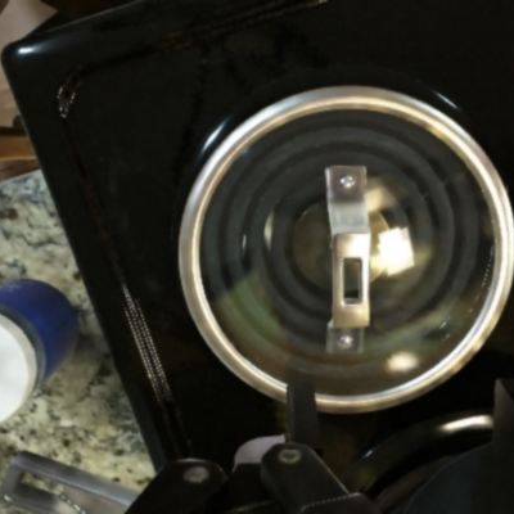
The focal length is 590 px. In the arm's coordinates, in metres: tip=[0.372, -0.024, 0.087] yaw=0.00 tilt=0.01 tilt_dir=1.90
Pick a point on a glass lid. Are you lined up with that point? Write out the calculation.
Glass lid: at (372, 307)
Where the gripper would land: (353, 305)
Offset right in the picture ≈ 0.013 m
Offset up in the picture ≈ -0.010 m
Picture right, in the arm's axes = (cos(yaw), sin(yaw)) = (cos(0.00), sin(0.00)) = (1.000, 0.000)
Picture up, in the arm's axes = (-sin(yaw), cos(yaw)) = (0.000, 1.000)
Move = offset right × picture right + offset up × picture up = 0.013 × (1.000, 0.000) + (-0.010) × (0.000, 1.000) = (0.013, -0.010) m
New position = tip + move = (0.372, -0.024) + (0.013, -0.010) = (0.385, -0.034) m
Length of the move = √(0.013² + (-0.010)²) = 0.016 m
Lined up (within 0.02 m)? 0.016 < 0.02, so yes
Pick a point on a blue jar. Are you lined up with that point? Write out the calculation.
Blue jar: at (52, 310)
Where the gripper would land: (353, 305)
Offset right in the picture ≈ -0.175 m
Offset up in the picture ≈ -0.024 m
Picture right, in the arm's axes = (cos(yaw), sin(yaw)) = (cos(0.00), sin(0.00)) = (1.000, 0.000)
Picture up, in the arm's axes = (-sin(yaw), cos(yaw)) = (0.000, 1.000)
Move = offset right × picture right + offset up × picture up = -0.175 × (1.000, 0.000) + (-0.024) × (0.000, 1.000) = (-0.175, -0.024) m
New position = tip + move = (0.372, -0.024) + (-0.175, -0.024) = (0.197, -0.048) m
Length of the move = √((-0.175)² + (-0.024)²) = 0.177 m
Lined up (within 0.02 m)? 0.177 ≥ 0.02, so no
